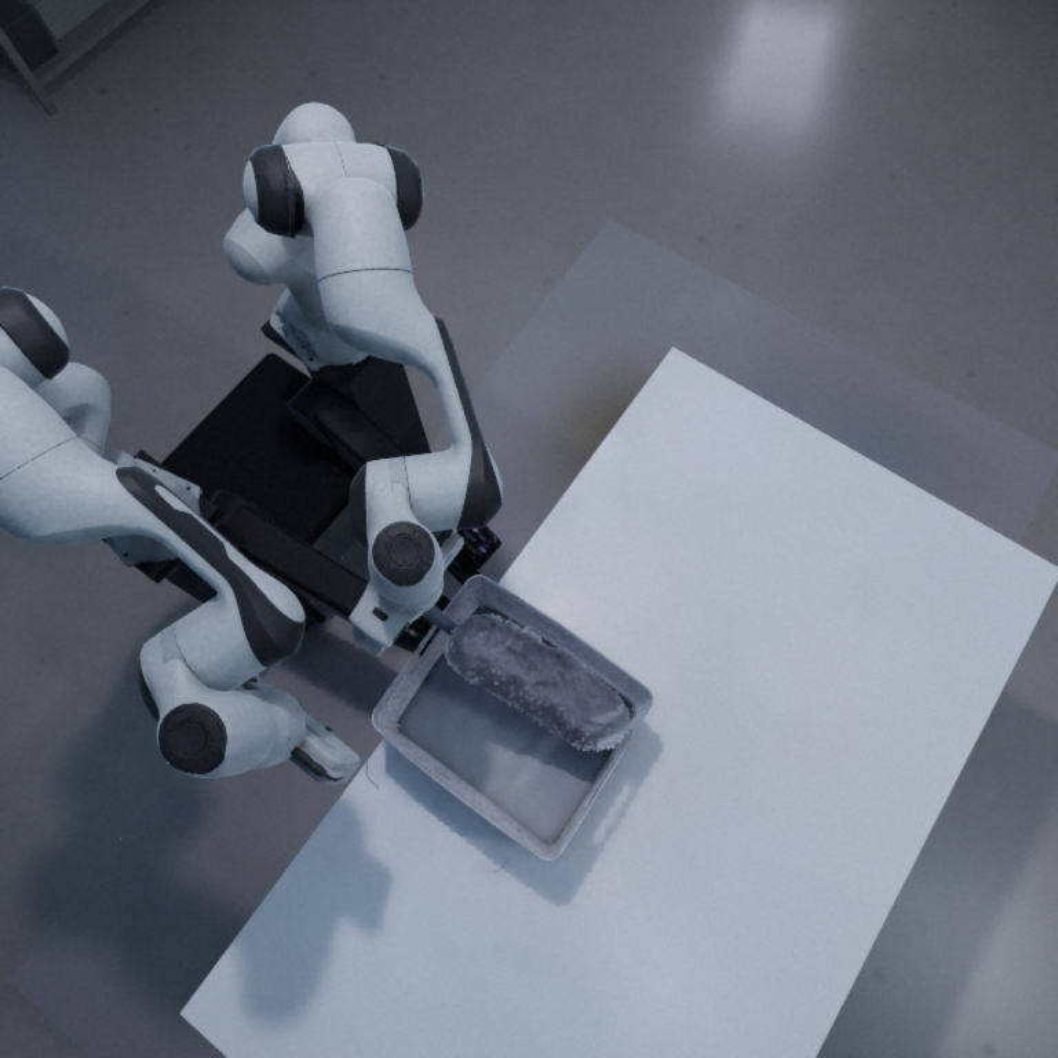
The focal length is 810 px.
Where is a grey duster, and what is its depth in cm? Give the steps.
Pixel: (507, 668)
Endpoints: (507, 703), (544, 643)
Apparent size = √((544 − 507)² + (703 − 643)²) = 70 px
Actual size ≈ 10.3 cm
Distance = focal length × actual size ÷ apparent size = 810 × 10.3 ÷ 70 = 119.2 cm
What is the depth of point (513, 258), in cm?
252.9
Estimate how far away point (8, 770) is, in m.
2.027
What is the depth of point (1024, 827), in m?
1.927
